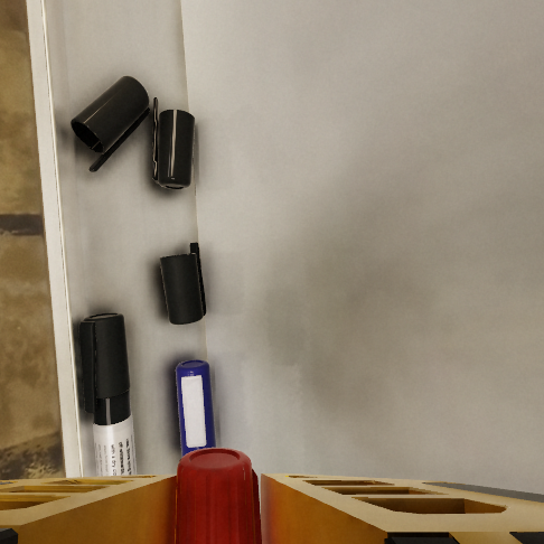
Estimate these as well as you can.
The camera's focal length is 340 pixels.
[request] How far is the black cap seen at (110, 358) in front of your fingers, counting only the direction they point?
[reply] 5.6 cm
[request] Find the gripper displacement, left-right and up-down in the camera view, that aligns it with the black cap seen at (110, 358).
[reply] 4.3 cm to the left, 2.2 cm up
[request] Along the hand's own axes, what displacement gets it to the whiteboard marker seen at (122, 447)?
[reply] 3.9 cm to the left, 1.2 cm down, 6.2 cm forward
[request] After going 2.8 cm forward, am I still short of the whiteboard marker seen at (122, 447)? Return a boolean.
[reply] true
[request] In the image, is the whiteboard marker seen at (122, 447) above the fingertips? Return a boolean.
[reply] true
